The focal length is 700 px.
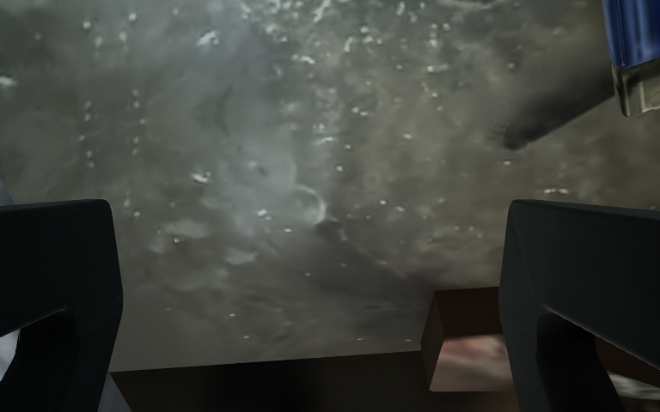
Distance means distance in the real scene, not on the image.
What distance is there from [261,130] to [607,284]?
0.662 ft

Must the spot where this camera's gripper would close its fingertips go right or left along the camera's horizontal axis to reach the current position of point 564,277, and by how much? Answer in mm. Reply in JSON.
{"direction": "right", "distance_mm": 23}

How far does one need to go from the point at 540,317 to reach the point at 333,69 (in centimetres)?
17.5

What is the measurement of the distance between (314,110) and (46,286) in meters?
0.186

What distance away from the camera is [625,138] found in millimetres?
255

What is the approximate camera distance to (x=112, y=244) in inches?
3.14

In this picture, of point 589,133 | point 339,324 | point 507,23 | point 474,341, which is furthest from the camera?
point 339,324

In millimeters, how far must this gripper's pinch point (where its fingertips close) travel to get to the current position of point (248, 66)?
160

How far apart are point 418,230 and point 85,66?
0.136 m

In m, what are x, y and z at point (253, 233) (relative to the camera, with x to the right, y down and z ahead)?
(-0.030, 0.011, 0.275)

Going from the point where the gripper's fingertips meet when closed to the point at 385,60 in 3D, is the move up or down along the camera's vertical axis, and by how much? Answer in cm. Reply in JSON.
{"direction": "up", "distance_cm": 5.4}

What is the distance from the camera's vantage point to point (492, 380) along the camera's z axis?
0.296m

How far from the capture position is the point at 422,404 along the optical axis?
30.3 cm

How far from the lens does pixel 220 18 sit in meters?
0.221

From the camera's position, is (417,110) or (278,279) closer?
(417,110)

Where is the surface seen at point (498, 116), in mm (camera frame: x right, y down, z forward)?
(59, -32, 247)

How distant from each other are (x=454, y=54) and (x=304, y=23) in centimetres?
5.0

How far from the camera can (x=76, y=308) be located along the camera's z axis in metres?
0.068

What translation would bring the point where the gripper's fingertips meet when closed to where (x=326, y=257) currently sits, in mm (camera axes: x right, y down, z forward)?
(1, 15, 203)

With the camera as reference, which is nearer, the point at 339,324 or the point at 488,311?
the point at 488,311

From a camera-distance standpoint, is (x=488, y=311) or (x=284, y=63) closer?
(x=284, y=63)

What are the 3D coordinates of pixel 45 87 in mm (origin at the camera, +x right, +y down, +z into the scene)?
(-94, -39, 233)

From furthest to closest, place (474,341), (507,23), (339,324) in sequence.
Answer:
(339,324) > (474,341) > (507,23)

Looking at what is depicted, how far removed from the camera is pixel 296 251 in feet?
0.925

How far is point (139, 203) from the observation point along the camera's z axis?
0.866 feet

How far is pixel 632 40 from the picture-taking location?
0.219 m

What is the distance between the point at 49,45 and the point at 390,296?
0.165 m
